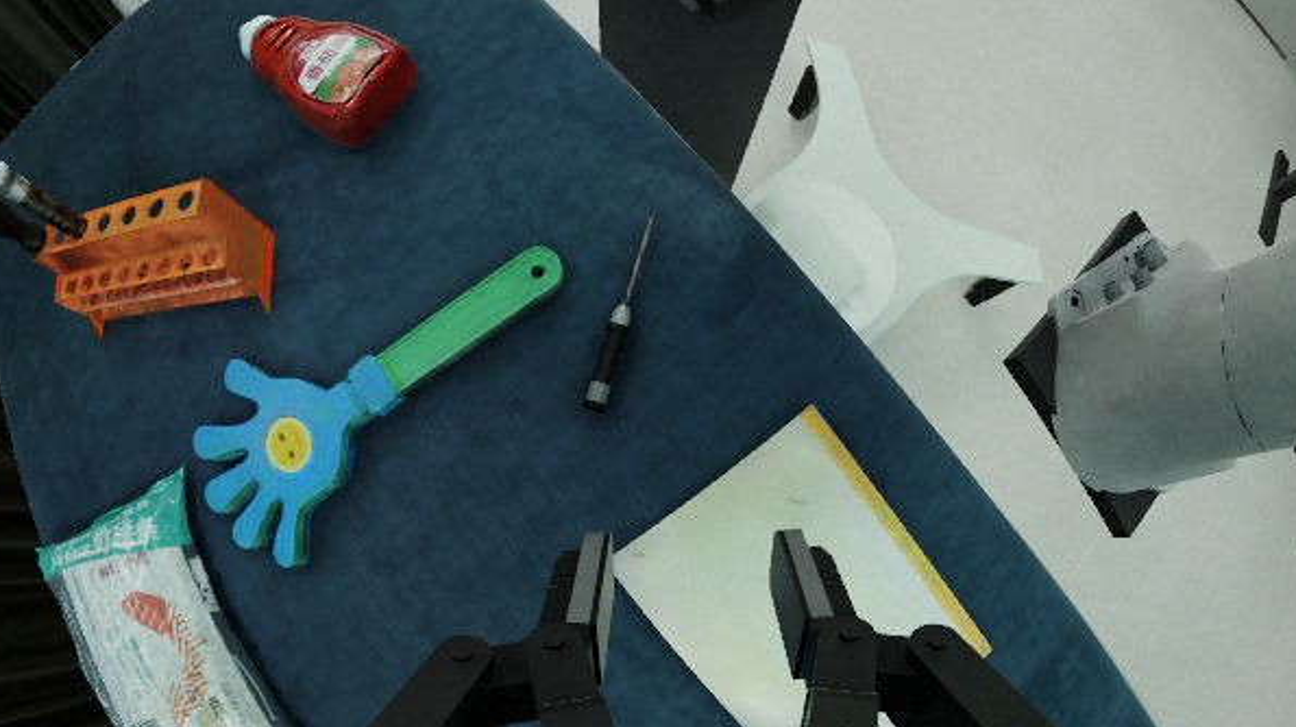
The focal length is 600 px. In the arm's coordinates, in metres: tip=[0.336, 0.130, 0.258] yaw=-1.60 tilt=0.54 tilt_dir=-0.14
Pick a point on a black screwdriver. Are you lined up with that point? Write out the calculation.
Black screwdriver: pixel (615, 340)
Spot straight below the gripper: (656, 518)
Gap right in the picture ≈ -0.024 m
Gap up in the picture ≈ 0.100 m
Picture right, in the arm's axes = (cos(yaw), sin(yaw)) = (cos(-1.60), sin(-1.60)) = (-0.029, -1.000)
Picture up, in the arm's axes = (-sin(yaw), cos(yaw)) = (1.000, -0.029)
Move = gap right * picture right + gap up * picture up = -0.024 * (-0.029, -1.000) + 0.100 * (1.000, -0.029) = (0.101, 0.021) m
Goal = tip + move = (0.336, 0.130) + (0.101, 0.021) = (0.437, 0.151) m
Length of the move = sqrt(0.101^2 + 0.021^2) = 0.103 m
Lined up (within 0.02 m)? 0.103 >= 0.02, so no
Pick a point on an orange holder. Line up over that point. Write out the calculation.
Orange holder: pixel (201, 233)
Spot straight below the gripper: (656, 518)
Gap right in the picture ≈ -0.278 m
Gap up in the picture ≈ 0.142 m
Picture right, in the arm's axes = (cos(yaw), sin(yaw)) = (cos(-1.60), sin(-1.60)) = (-0.029, -1.000)
Picture up, in the arm's axes = (-sin(yaw), cos(yaw)) = (1.000, -0.029)
Move = gap right * picture right + gap up * picture up = -0.278 * (-0.029, -1.000) + 0.142 * (1.000, -0.029) = (0.150, 0.274) m
Goal = tip + move = (0.336, 0.130) + (0.150, 0.274) = (0.486, 0.404) m
Length of the move = sqrt(0.150^2 + 0.274^2) = 0.312 m
Already lined up (within 0.02 m)? 0.312 >= 0.02, so no
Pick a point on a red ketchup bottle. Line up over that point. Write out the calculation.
Red ketchup bottle: pixel (371, 72)
Spot straight below the gripper: (656, 518)
Gap right in the picture ≈ -0.190 m
Gap up in the picture ≈ 0.262 m
Picture right, in the arm's axes = (cos(yaw), sin(yaw)) = (cos(-1.60), sin(-1.60)) = (-0.029, -1.000)
Picture up, in the arm's axes = (-sin(yaw), cos(yaw)) = (1.000, -0.029)
Move = gap right * picture right + gap up * picture up = -0.190 * (-0.029, -1.000) + 0.262 * (1.000, -0.029) = (0.268, 0.182) m
Goal = tip + move = (0.336, 0.130) + (0.268, 0.182) = (0.604, 0.312) m
Length of the move = sqrt(0.268^2 + 0.182^2) = 0.324 m
Already lined up (within 0.02 m)? 0.324 >= 0.02, so no
